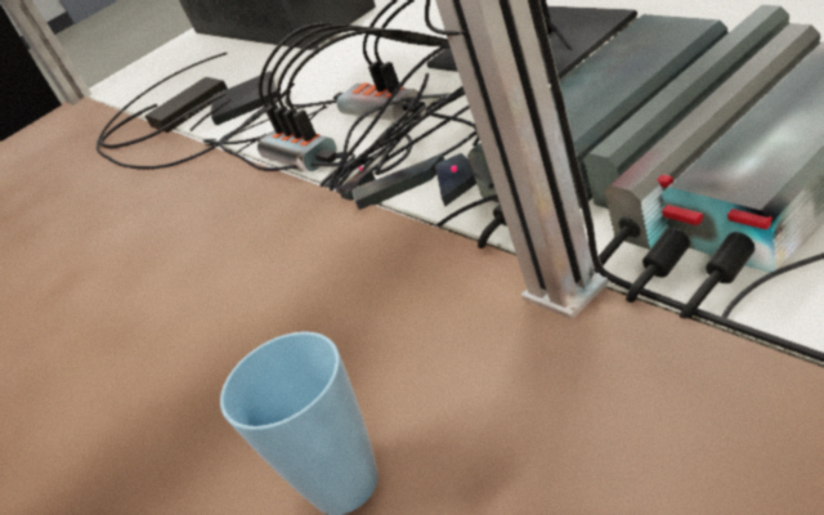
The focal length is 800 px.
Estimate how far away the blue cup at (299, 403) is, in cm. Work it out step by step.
Actual span ≈ 12.4 cm
Opposite edges: (251, 351), (376, 485)
Span in the image = √((376 - 251)² + (485 - 351)²) = 183 px
Depth = focal length · actual span / span in the image = 800 · 12.4 / 183 = 54.2 cm
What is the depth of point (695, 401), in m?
0.52
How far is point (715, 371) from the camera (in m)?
0.53
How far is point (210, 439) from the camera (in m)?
0.64
